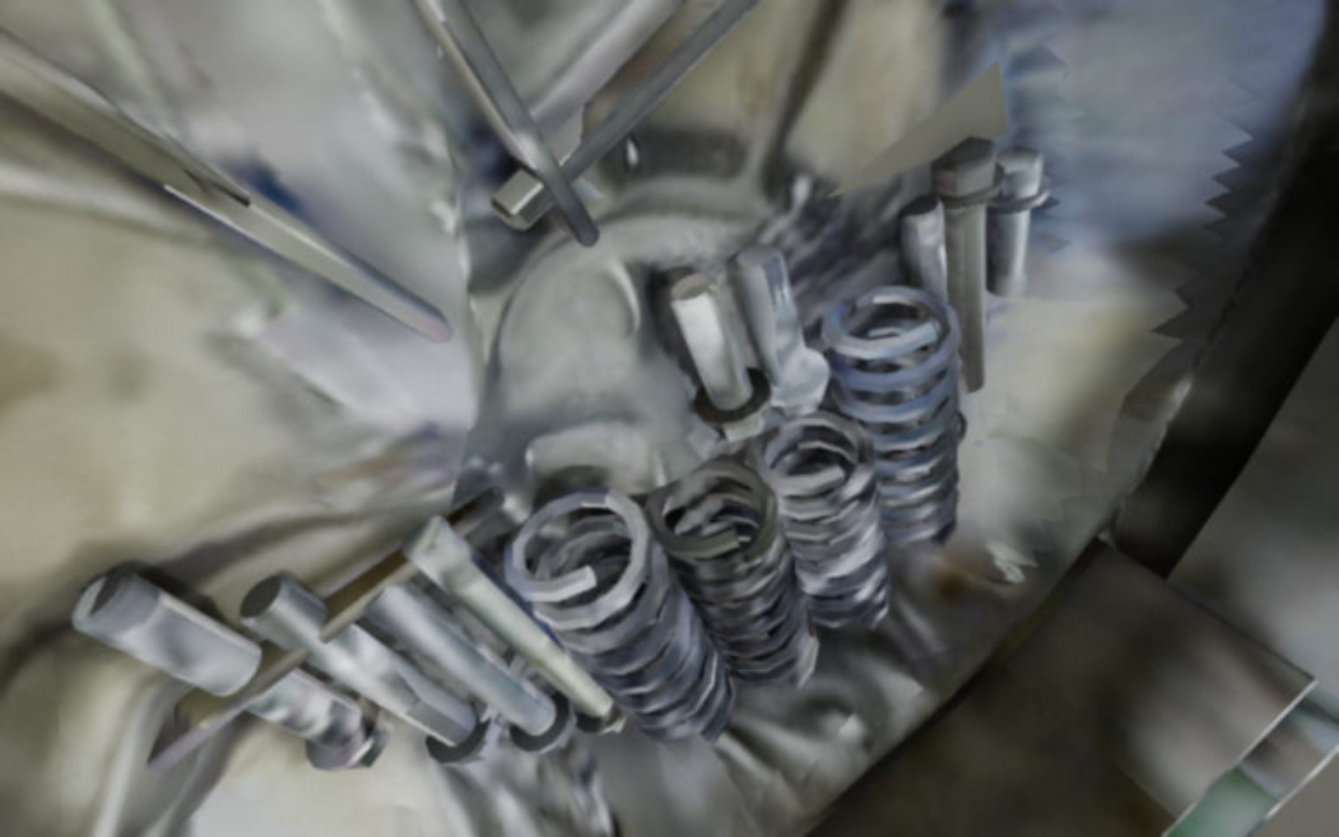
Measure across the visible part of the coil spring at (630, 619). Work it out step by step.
True size ≈ 1.5 cm
Edge pixels: (580, 662), (678, 580)
Size in the image = sqrt((678 - 580)^2 + (662 - 580)^2) = 128 px
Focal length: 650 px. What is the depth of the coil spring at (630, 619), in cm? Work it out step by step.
Distance = focal length * true size / size in the image = 650 * 1.5 / 128 = 7.6 cm
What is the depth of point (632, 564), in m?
0.069
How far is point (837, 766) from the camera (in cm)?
9.9
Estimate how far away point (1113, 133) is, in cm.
7.6
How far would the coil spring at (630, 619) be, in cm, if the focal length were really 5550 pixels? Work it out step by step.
Distance = focal length * true size / size in the image = 5550 * 1.5 / 128 = 65.0 cm
